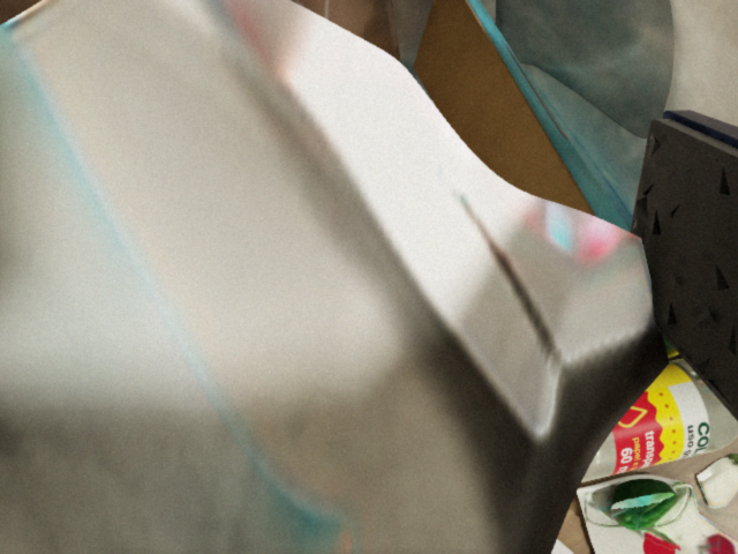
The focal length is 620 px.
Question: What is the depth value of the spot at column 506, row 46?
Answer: around 0.155m

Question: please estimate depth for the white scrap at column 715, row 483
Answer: around 0.255m

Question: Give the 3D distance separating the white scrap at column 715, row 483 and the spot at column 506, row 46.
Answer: around 0.204m

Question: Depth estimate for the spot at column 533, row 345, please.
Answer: around 0.078m

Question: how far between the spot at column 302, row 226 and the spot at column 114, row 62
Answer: around 0.024m

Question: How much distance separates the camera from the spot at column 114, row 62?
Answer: around 0.060m

